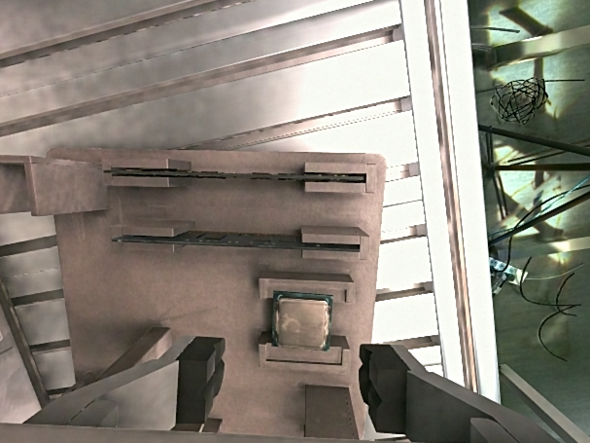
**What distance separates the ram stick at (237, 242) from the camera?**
Approx. 0.119 m.

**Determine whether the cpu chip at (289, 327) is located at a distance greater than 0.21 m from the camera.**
No.

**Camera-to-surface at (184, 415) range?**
Approx. 0.064 m.

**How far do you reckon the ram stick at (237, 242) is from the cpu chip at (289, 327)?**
Approx. 0.063 m.

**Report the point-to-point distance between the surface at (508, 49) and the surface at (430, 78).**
Approx. 1.106 m.

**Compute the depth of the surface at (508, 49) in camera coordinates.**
Approx. 0.813 m.

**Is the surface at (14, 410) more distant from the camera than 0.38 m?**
No.

